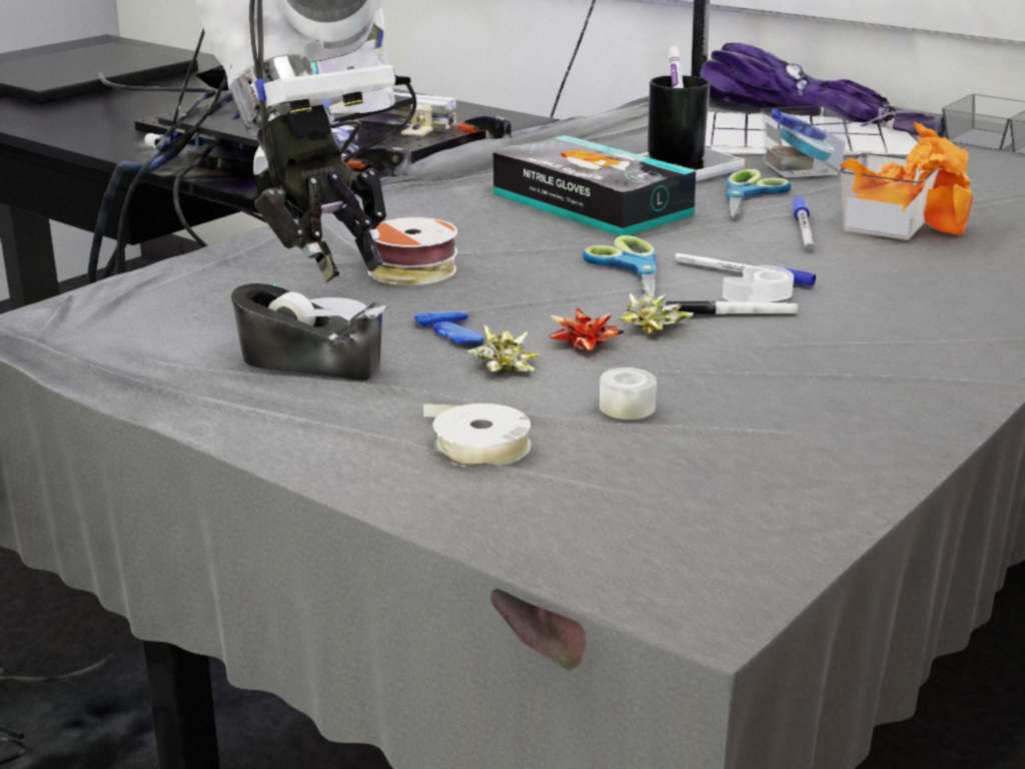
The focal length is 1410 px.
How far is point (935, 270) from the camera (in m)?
1.598
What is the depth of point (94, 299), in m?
1.506
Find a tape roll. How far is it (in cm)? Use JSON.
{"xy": [632, 396], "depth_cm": 123.1}
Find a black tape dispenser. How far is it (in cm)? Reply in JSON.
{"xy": [288, 318], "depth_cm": 131.8}
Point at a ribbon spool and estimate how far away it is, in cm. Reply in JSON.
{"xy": [464, 443], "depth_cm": 115.2}
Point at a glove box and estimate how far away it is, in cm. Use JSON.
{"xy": [601, 201], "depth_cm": 171.3}
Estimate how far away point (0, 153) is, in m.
2.405
